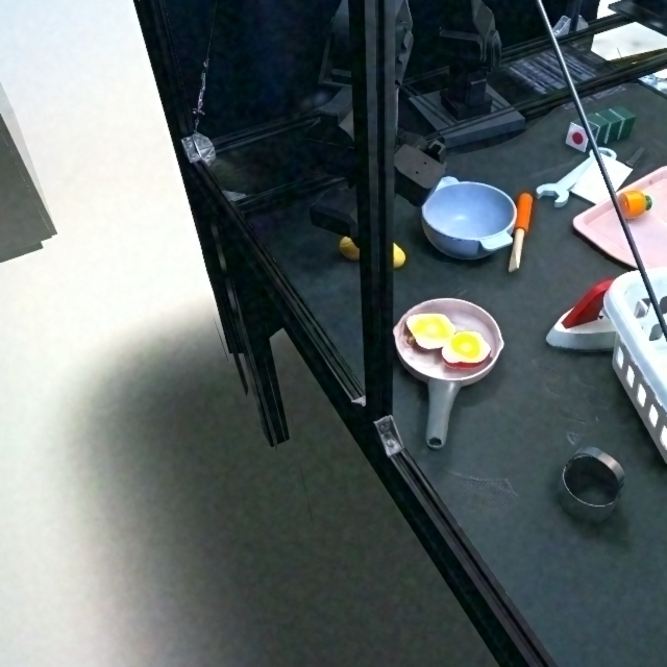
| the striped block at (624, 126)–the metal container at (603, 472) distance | 0.613 m |
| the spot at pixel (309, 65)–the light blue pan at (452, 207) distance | 0.393 m |
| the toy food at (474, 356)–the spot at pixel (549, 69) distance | 0.725 m |
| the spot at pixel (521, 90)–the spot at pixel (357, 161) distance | 0.828 m |
